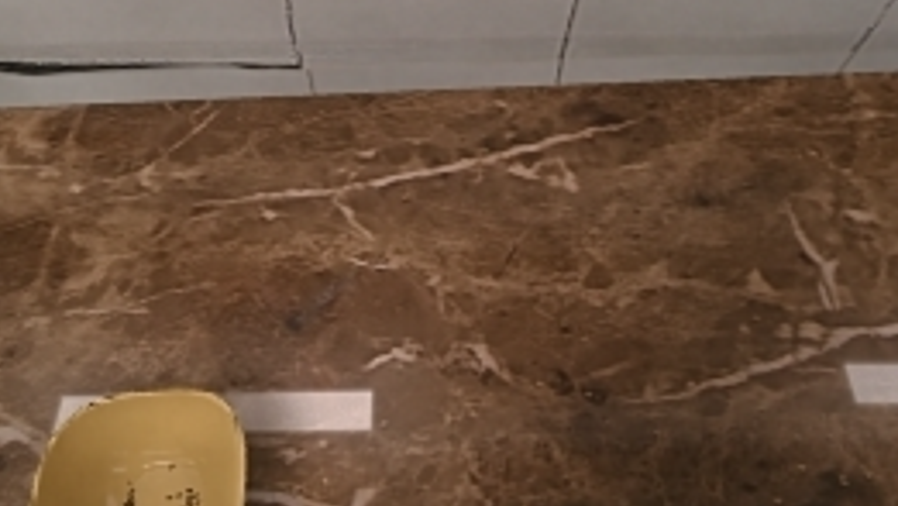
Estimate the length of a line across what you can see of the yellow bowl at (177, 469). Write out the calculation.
Actual size ~ 9.2 cm
Edges: (31, 504), (244, 504)
Size in pixels = 244 - 31 = 213 px
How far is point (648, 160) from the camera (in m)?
0.43
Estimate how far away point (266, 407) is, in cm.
36.0
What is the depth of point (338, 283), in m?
0.40
